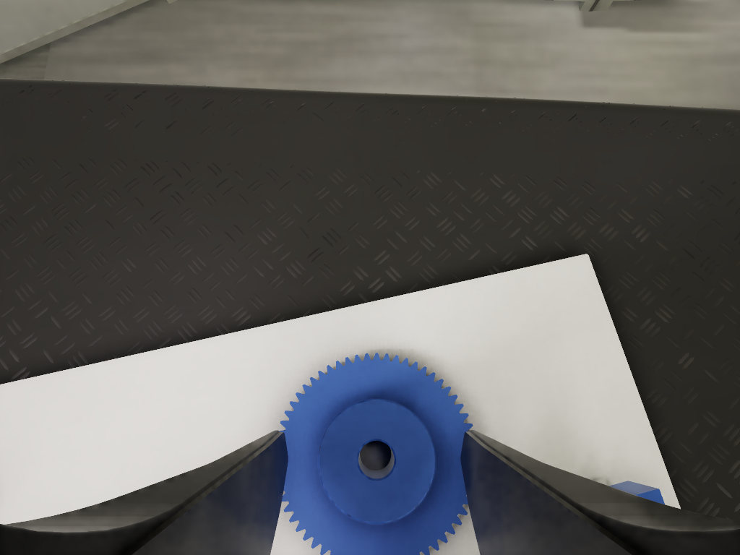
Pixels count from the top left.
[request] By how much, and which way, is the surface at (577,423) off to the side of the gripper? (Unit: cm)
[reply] Close to 6.7 centimetres to the right.
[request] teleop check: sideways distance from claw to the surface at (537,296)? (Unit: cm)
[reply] From here, 5.7 centimetres to the right.
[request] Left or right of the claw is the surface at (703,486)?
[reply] Should be right.
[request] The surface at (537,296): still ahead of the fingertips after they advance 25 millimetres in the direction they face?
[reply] yes
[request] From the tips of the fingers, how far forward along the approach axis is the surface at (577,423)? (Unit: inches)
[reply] About 1.0 inches.
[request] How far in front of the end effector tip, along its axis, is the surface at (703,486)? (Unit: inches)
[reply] It's 0.5 inches.
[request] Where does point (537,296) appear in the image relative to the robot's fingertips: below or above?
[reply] In the image, point (537,296) is above the robot's fingertips.
